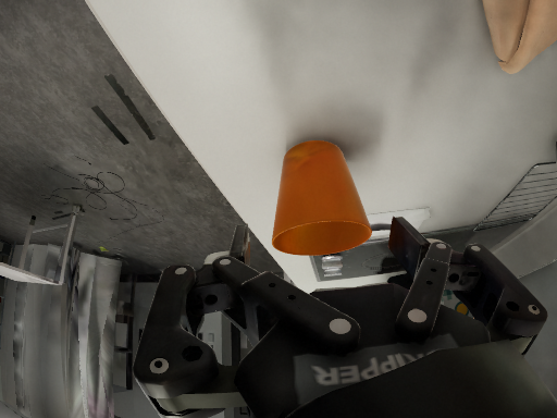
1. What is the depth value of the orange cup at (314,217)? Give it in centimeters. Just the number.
18
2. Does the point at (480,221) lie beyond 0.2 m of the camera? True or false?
true
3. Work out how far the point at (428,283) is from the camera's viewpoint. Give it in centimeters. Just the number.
9
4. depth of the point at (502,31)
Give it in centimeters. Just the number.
11
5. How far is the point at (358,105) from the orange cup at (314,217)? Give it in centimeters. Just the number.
9
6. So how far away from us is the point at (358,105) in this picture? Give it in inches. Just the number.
8
